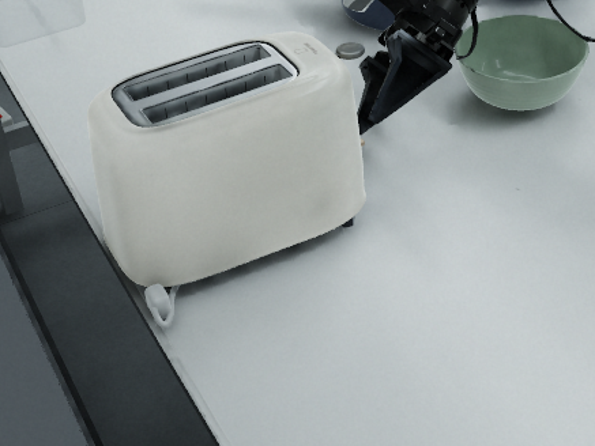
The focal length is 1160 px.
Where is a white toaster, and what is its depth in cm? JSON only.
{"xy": [275, 125], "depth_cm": 95.8}
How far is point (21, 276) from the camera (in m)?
2.086
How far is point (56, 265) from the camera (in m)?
2.227
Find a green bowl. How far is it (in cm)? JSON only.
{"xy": [516, 75], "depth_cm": 123.8}
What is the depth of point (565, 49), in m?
1.219
